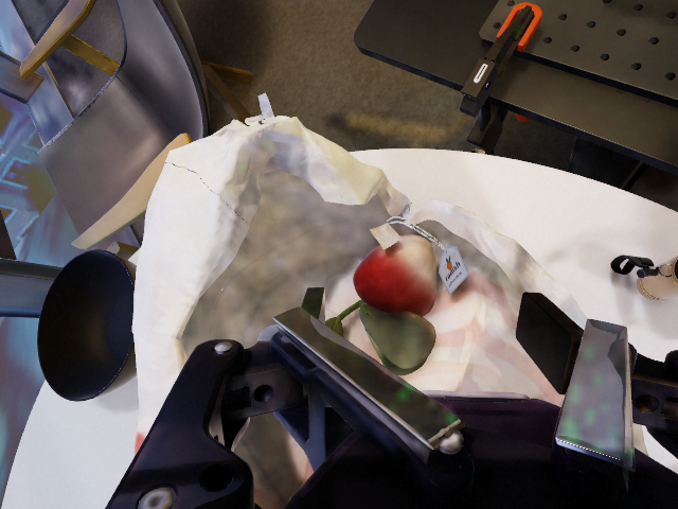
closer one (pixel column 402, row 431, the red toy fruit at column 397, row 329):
pixel column 402, row 431
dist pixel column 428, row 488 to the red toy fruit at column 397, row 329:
276 mm
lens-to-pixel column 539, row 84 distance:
380 mm
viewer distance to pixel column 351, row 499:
71 mm
